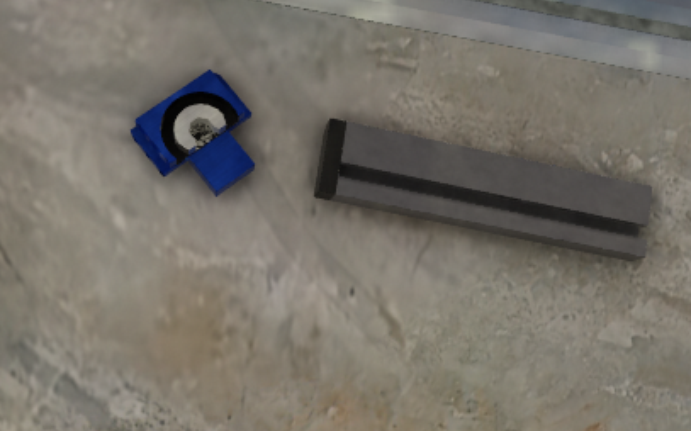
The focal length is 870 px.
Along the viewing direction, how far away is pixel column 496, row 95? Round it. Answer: 44 centimeters from the camera.
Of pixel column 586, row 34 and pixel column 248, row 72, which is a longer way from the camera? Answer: My answer is pixel column 586, row 34.
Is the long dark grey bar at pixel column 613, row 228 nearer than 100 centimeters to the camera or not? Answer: Yes
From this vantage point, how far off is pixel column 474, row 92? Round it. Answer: I'd estimate 43 centimeters.
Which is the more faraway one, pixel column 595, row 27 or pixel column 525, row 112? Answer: Pixel column 595, row 27 is deeper.
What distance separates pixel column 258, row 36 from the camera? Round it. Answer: The depth is 41 centimeters.
